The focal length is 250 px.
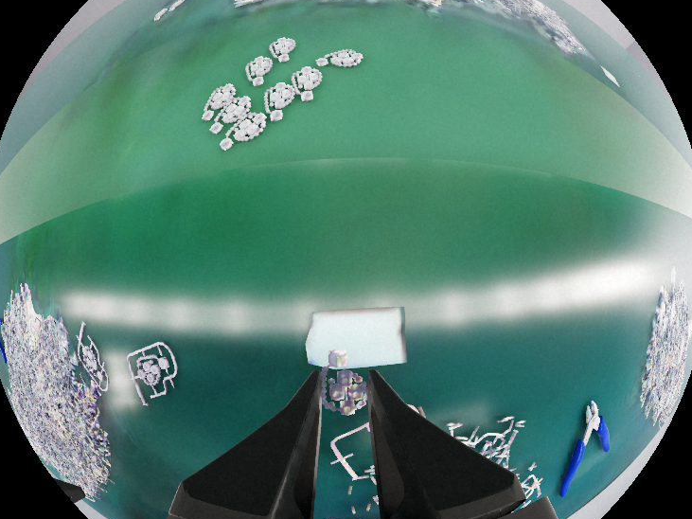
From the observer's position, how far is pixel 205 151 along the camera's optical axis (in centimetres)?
13.8

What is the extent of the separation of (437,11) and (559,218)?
24.1cm

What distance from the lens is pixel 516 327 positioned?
0.428 feet

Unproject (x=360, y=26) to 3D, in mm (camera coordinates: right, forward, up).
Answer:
(13, 153, 206)

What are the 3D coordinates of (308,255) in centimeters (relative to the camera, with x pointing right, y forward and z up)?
(-2.0, 13.3, 0.2)

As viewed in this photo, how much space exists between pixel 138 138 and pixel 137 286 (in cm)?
12.2

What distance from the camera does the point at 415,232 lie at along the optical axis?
0.135 metres

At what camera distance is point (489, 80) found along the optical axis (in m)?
0.150

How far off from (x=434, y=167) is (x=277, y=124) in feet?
0.335

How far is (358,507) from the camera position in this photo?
116mm

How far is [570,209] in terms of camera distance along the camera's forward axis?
140 millimetres

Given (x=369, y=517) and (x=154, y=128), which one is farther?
(x=154, y=128)

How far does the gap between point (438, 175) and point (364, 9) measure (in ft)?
0.642

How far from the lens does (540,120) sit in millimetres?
148

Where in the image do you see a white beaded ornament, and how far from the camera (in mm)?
[301, 80], 141 mm

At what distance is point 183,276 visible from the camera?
5.13 inches

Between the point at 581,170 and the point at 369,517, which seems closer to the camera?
the point at 369,517
